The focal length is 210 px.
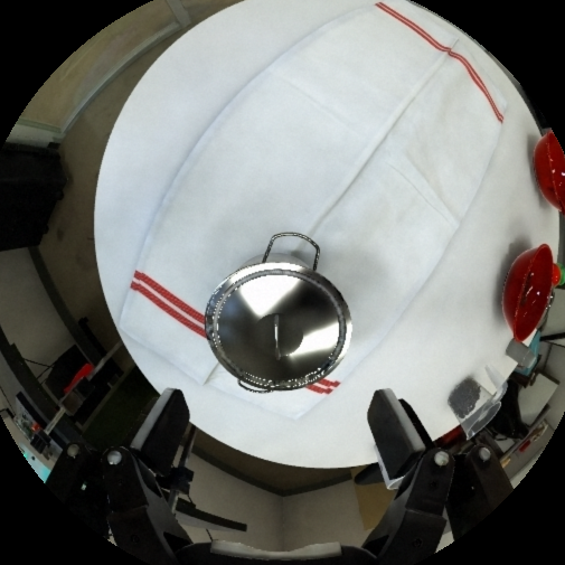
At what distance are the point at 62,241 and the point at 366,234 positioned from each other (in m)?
1.70

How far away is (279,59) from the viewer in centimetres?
13.2

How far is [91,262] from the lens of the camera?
91.4 cm

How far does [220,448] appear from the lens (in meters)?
1.39

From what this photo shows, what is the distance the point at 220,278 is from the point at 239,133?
0.14 m

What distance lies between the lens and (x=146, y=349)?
0.23 metres

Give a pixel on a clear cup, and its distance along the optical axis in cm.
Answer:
(482, 410), 18.6 cm

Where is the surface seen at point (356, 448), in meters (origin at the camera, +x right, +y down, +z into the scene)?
(0.138, 0.309, 0.300)

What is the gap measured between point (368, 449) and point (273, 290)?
0.40 meters

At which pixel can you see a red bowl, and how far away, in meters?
(511, 301), 0.177 meters

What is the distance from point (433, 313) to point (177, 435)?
0.922 ft

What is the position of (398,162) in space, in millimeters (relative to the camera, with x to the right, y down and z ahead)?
(110, -113, 160)

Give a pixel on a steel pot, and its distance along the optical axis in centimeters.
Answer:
(266, 254), 13.7 centimeters

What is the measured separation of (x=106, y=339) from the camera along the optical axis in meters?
1.06

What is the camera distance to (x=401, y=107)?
141mm

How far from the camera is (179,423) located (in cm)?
7.1

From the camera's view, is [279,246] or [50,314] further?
[50,314]

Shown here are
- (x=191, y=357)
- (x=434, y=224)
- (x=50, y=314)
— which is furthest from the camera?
(x=50, y=314)

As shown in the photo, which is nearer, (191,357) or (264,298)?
(264,298)

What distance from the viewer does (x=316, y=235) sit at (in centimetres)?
18.7
